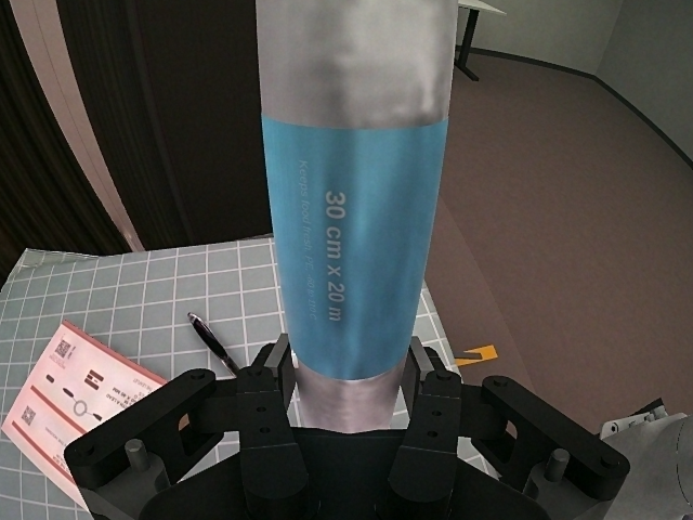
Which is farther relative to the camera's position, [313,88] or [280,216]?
[280,216]

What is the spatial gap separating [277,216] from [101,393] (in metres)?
0.361

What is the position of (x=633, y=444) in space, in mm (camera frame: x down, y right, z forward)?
(207, 323, 266)

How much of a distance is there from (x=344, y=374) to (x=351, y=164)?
0.070 metres

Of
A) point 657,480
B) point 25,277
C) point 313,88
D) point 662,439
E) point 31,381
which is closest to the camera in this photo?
point 313,88

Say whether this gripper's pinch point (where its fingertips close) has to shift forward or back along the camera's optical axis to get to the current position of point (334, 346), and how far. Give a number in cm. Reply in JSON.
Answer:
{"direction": "back", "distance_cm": 4.8}

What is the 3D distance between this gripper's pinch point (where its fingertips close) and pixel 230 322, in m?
0.312

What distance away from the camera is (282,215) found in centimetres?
8.4

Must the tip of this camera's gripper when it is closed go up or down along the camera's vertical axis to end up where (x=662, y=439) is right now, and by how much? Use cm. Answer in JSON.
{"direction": "down", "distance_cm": 14.3}

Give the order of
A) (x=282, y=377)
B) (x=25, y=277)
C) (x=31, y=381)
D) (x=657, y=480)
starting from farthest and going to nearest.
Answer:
(x=25, y=277), (x=31, y=381), (x=657, y=480), (x=282, y=377)

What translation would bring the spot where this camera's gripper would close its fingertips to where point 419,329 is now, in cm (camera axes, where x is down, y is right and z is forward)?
(4.5, 9.2, 28.7)

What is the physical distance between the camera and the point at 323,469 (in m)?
0.067

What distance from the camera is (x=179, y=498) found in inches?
2.10

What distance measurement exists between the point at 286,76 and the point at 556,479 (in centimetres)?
10.8

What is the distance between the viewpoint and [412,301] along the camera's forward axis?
10.1 centimetres

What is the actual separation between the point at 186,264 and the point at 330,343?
0.432 metres

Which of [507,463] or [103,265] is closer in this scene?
[507,463]

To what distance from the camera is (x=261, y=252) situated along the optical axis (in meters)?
0.495

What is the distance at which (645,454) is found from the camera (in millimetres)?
238

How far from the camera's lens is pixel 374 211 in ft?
0.245

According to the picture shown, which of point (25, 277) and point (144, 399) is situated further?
point (25, 277)

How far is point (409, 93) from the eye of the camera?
61 mm

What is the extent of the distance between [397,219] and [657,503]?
0.412 metres

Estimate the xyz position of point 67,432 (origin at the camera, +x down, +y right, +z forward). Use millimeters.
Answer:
(185, -298, 263)

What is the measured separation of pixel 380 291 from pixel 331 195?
0.098 feet

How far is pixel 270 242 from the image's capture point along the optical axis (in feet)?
1.668

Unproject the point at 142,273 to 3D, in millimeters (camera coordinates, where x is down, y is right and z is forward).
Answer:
(20, -296, 455)
